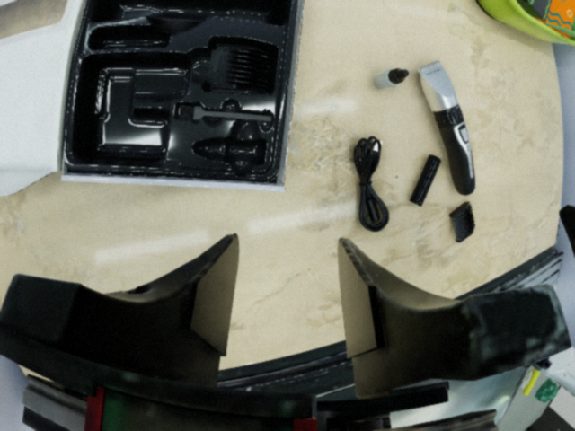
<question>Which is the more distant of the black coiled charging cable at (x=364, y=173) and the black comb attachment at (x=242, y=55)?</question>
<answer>My answer is the black coiled charging cable.</answer>
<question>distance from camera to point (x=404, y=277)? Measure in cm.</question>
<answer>Somewhere near 37.4 centimeters.</answer>
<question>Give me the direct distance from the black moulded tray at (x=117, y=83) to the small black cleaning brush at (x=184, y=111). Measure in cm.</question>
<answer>Around 9.4 centimeters, point to point.</answer>
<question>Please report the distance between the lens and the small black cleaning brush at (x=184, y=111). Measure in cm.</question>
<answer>Approximately 22.4 centimeters.</answer>
